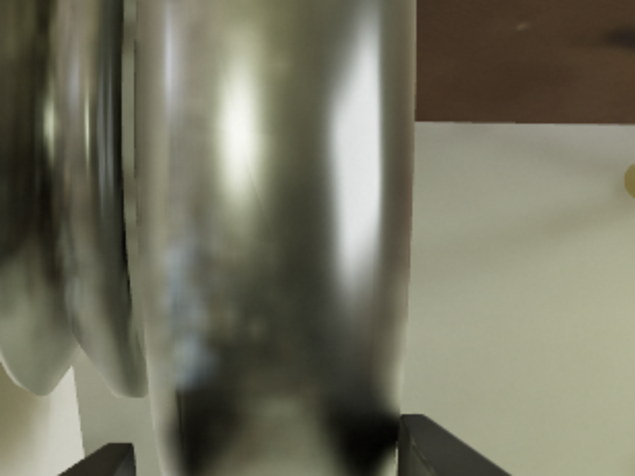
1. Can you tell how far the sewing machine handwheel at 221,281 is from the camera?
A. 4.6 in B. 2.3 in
A. 4.6 in
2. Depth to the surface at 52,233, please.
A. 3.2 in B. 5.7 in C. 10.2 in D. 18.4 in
B. 5.7 in
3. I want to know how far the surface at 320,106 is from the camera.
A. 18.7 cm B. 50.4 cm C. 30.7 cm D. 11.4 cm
D. 11.4 cm
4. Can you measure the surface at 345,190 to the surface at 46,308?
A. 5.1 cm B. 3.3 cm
A. 5.1 cm
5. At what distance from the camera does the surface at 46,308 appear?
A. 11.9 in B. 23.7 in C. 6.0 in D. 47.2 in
C. 6.0 in
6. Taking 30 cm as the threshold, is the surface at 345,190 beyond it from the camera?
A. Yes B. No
B. No
